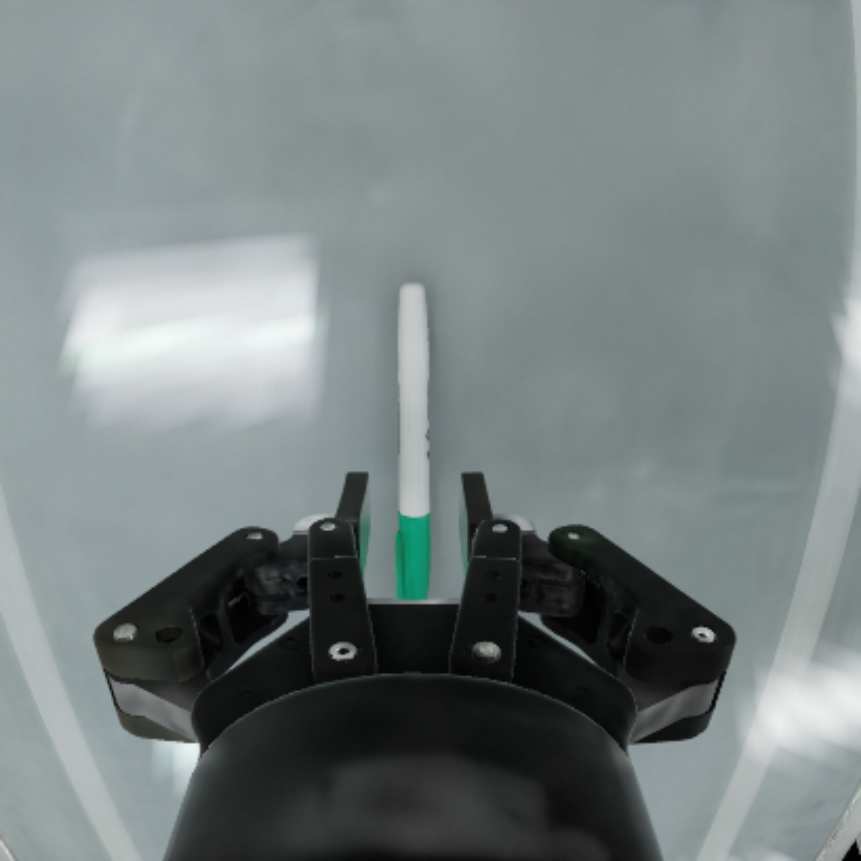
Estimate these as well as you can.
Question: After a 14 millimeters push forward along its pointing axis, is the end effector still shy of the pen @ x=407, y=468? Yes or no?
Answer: Yes.

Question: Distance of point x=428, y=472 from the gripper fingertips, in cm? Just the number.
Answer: 2.9

